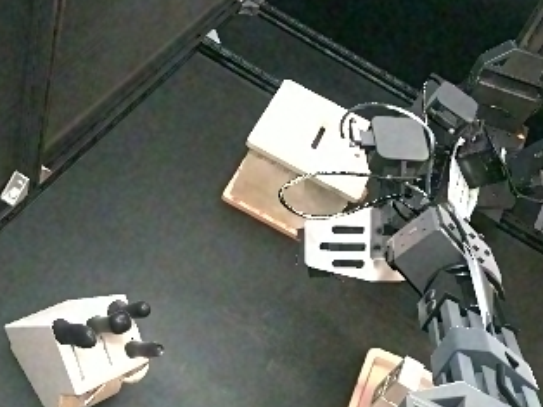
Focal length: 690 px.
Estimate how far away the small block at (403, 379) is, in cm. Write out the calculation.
Physical size: about 5.0 cm
Opposite edges: (392, 403), (413, 360)
Apparent size = sqrt((413 - 392)^2 + (403 - 360)^2) = 48 px
Distance = focal length * physical size / apparent size = 690 * 5.0 / 48 = 71.9 cm
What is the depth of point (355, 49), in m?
1.201
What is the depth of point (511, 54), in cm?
89.6
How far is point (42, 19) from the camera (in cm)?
61.7
